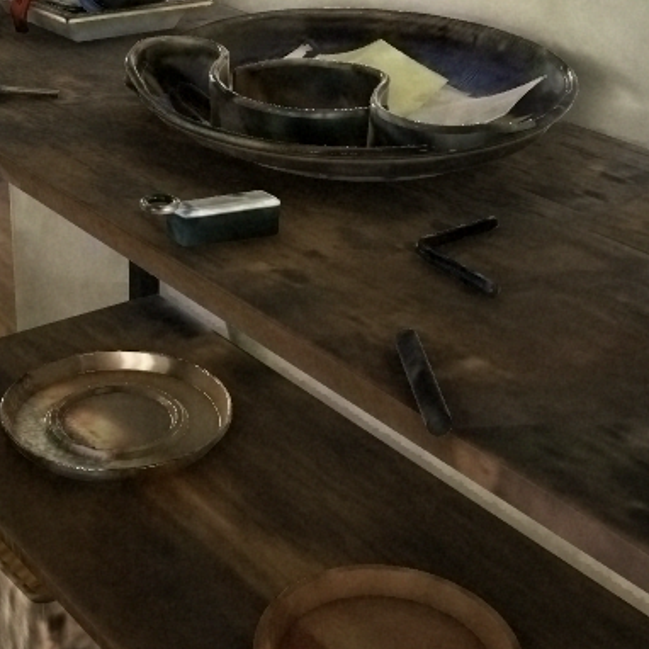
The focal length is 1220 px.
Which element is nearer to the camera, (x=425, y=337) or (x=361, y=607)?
(x=425, y=337)

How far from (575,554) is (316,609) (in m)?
0.23

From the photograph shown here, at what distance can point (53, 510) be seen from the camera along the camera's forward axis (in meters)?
0.96

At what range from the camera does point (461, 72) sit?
0.85m

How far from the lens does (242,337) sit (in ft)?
4.08

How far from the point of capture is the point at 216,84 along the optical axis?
0.70 m

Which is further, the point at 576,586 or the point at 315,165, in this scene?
the point at 576,586

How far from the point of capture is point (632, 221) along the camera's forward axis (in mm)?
682

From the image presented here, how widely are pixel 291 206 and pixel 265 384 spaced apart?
506mm

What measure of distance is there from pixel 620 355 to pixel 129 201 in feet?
0.92

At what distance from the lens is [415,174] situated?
0.67m

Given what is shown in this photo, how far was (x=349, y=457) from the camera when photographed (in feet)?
3.47

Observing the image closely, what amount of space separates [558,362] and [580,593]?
1.439 feet

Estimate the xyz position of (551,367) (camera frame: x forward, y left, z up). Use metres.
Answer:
(0.524, -0.097, -0.018)

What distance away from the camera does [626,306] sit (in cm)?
58.3

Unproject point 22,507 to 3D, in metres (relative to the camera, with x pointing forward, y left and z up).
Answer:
(0.962, 0.241, -0.146)

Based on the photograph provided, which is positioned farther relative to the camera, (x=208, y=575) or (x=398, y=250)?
(x=208, y=575)
